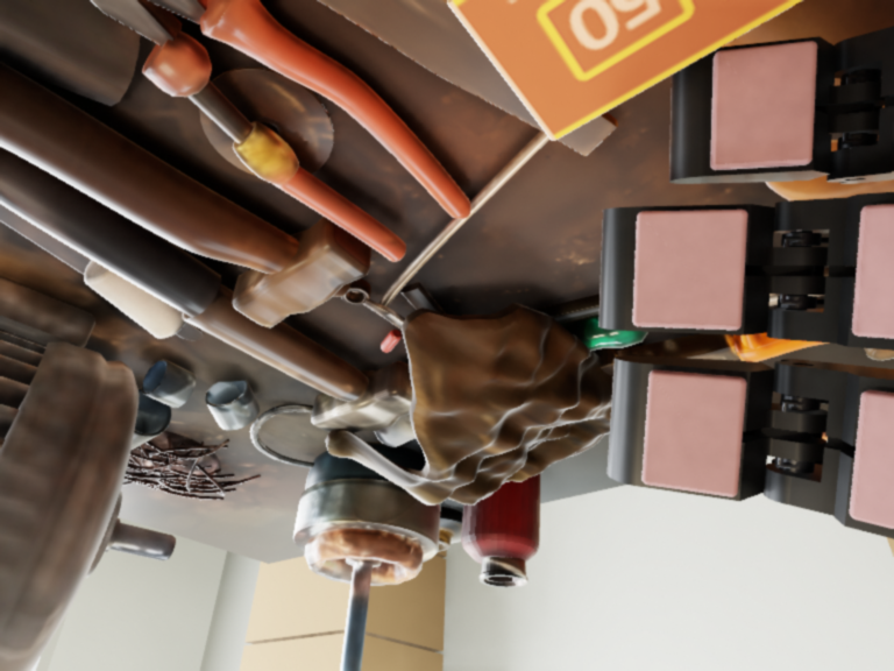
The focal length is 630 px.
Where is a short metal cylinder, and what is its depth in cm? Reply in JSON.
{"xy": [234, 410], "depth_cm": 41.6}
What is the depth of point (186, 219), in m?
0.268
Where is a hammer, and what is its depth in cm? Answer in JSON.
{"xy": [97, 152], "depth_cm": 24.5}
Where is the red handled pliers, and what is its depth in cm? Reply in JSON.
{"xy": [265, 36], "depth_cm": 21.4}
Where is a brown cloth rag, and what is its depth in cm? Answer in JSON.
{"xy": [533, 401], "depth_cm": 33.8}
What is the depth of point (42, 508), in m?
0.281
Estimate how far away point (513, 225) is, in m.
0.304
